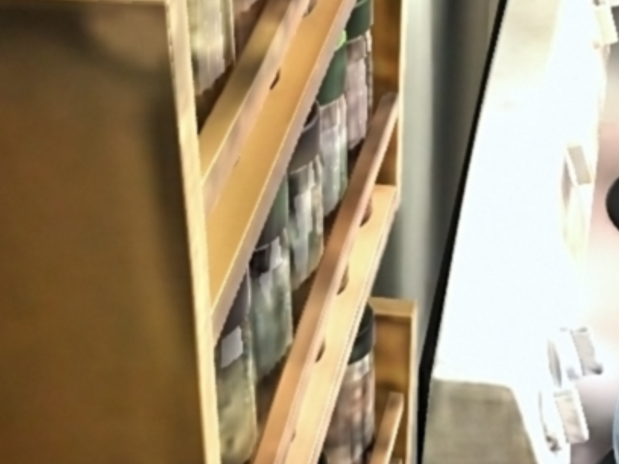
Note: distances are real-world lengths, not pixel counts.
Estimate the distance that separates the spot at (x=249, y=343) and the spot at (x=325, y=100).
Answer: approx. 12.6 cm
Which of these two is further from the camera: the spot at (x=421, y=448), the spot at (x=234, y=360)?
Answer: the spot at (x=421, y=448)
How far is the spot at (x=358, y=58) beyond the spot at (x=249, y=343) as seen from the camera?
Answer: approx. 14.3 cm
